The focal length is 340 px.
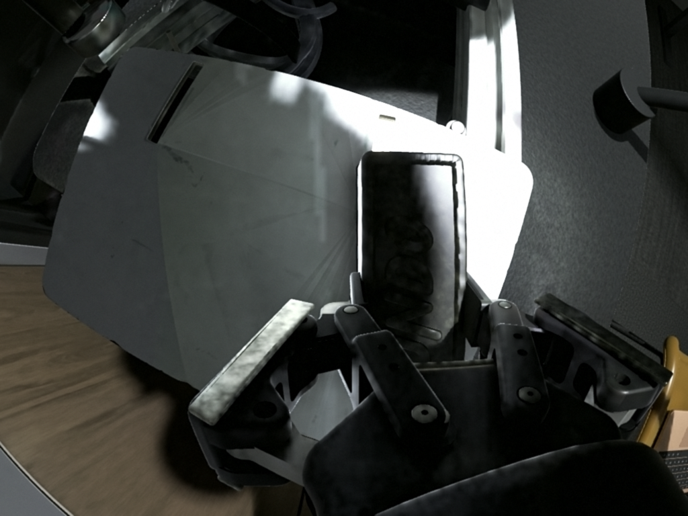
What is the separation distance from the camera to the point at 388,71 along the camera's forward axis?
26.4 cm

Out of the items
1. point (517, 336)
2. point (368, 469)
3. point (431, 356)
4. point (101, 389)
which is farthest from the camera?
point (101, 389)

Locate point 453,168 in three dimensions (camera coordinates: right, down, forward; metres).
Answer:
(0.051, -0.042, 0.151)

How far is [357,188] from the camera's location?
175 millimetres

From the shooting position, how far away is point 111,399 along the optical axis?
477mm

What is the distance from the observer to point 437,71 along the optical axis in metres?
0.26

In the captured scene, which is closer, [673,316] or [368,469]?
[368,469]

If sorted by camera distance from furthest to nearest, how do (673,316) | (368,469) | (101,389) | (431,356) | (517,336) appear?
(673,316), (101,389), (431,356), (517,336), (368,469)

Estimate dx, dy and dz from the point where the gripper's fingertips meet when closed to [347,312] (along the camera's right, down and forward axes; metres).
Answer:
(-0.032, 0.005, -0.050)

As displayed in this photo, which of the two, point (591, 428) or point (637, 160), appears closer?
point (591, 428)

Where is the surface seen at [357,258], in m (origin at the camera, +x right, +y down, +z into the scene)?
(0.007, 0.000, 0.174)

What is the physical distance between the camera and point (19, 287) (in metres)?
0.56

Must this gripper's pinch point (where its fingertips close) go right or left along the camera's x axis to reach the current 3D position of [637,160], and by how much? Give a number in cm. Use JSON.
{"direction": "right", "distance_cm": 27.9}

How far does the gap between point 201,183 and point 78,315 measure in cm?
13.4

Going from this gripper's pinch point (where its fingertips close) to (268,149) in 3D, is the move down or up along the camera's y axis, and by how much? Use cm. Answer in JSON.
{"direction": "up", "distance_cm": 7.6}

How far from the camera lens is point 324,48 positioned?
0.27m

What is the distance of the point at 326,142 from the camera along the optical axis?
7.23 inches

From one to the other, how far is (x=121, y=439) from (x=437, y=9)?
68.6 centimetres

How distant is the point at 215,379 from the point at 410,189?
0.12 metres

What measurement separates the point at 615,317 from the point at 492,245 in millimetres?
1472

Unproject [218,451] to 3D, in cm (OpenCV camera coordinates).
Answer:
(-3.3, 5.0, 7.4)

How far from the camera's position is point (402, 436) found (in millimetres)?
67

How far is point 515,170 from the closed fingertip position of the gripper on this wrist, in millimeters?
97

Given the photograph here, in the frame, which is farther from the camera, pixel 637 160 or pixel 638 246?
pixel 638 246

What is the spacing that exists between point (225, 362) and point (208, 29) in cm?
26.1

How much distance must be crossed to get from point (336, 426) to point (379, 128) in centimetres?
16.4

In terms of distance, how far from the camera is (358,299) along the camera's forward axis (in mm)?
134
